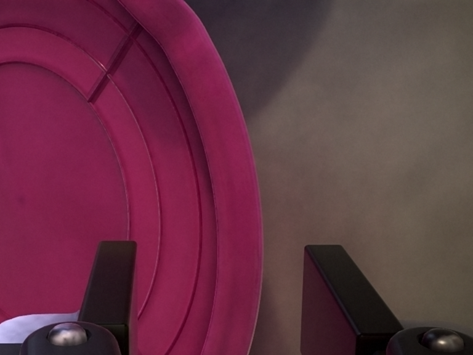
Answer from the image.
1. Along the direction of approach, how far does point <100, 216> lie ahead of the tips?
6.5 centimetres
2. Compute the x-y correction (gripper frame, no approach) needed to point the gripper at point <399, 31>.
right 6.1 centimetres; up 5.1 centimetres
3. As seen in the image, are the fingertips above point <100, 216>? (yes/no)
no
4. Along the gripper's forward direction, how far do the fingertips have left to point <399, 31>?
8.7 centimetres
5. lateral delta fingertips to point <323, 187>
right 3.7 centimetres
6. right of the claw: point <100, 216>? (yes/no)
no
